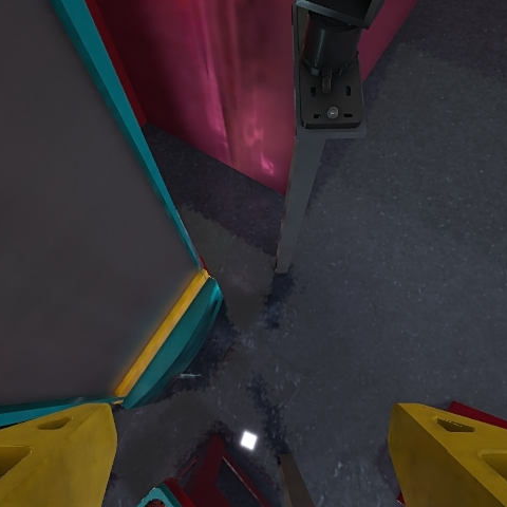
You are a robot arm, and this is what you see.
**Question:** need to line the fingers up with point 91,45, which way, left or right?
**Answer:** left

**Question:** how far is point 49,11 in front of gripper along the direction its pointing
Answer in cm.
**Answer:** 27.2

**Question:** How far must you still advance to be level with point 91,45 in cm?
**Answer:** 29.8

